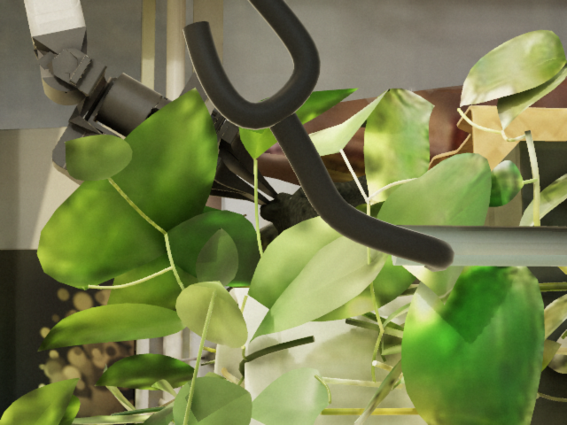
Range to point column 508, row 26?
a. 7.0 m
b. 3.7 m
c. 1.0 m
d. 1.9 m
b
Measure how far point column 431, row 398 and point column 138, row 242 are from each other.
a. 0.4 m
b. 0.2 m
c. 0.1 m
a
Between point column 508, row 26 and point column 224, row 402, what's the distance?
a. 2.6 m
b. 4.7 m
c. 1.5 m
a
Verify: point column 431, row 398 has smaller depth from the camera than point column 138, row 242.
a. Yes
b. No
a
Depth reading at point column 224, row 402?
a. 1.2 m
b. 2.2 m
a
